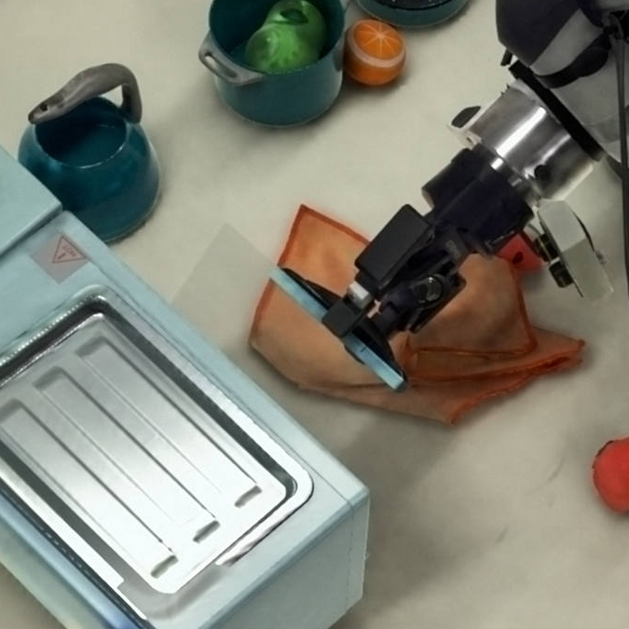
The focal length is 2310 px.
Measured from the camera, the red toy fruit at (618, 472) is 1.74 meters away.
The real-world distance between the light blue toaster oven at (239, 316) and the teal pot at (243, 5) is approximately 0.35 meters.
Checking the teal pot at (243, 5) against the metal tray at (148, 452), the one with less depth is the metal tray.
